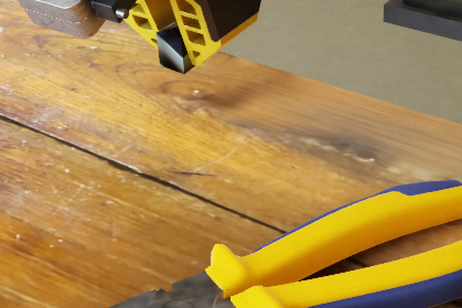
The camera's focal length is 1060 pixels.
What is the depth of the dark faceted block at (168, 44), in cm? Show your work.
True size ≈ 2.6 cm
Opposite edges: (162, 28), (180, 72)
Size in pixels = √((180 − 162)² + (72 − 28)²) = 48 px
Distance from the camera = focal length × true size / size in pixels = 1060 × 2.6 / 48 = 57.4 cm
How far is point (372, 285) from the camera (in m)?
0.403
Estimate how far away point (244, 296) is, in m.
0.399
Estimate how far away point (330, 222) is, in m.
0.439
